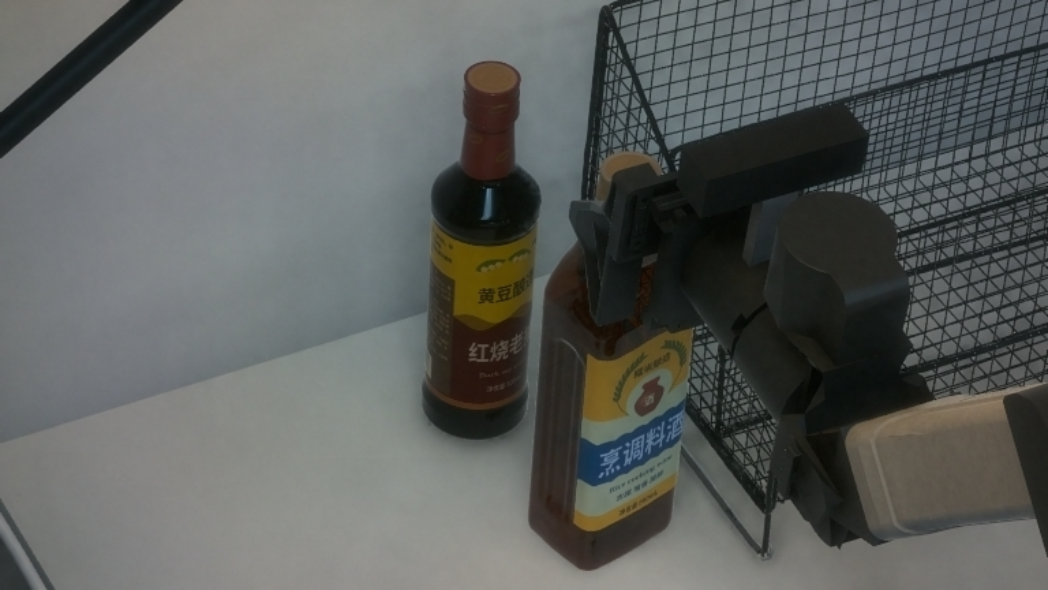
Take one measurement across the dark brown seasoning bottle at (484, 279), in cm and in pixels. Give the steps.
Real size ≈ 6.0 cm
Opposite edges: (428, 277), (533, 282)
Apparent size = √((533 − 428)² + (282 − 277)²) = 105 px
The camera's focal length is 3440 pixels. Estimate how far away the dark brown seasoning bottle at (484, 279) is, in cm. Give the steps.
Depth = focal length × real size ÷ apparent size = 3440 × 6.0 ÷ 105 = 196.6 cm
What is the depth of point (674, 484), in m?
1.951
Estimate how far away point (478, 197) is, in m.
1.916
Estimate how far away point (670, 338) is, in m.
1.864
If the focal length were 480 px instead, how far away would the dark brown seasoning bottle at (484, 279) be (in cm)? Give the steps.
Depth = focal length × real size ÷ apparent size = 480 × 6.0 ÷ 105 = 27.4 cm
